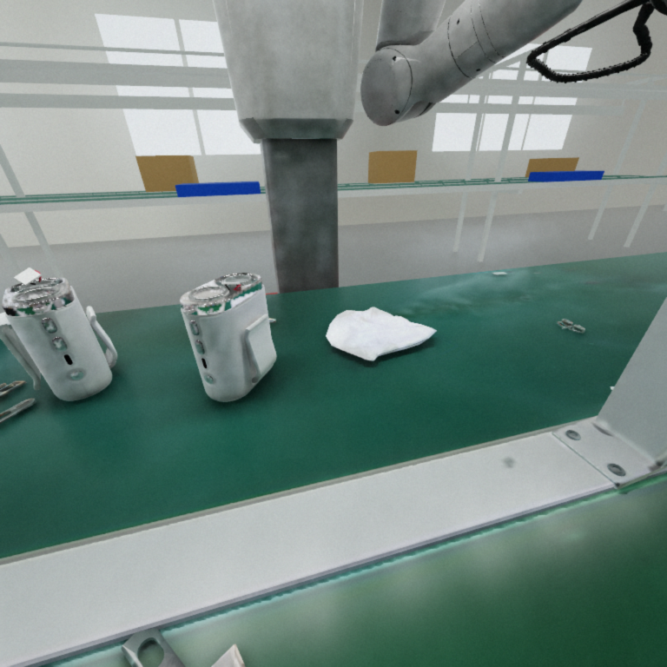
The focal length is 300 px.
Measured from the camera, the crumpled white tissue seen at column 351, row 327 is 30.0 cm away.
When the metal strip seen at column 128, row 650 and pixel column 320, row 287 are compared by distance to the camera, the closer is the metal strip seen at column 128, row 650.
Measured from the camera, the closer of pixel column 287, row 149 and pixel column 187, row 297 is pixel column 187, row 297.
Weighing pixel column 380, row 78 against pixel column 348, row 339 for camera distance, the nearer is pixel column 348, row 339.
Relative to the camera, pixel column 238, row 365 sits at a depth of 21.4 cm.
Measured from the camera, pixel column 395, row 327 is 29.6 cm away.
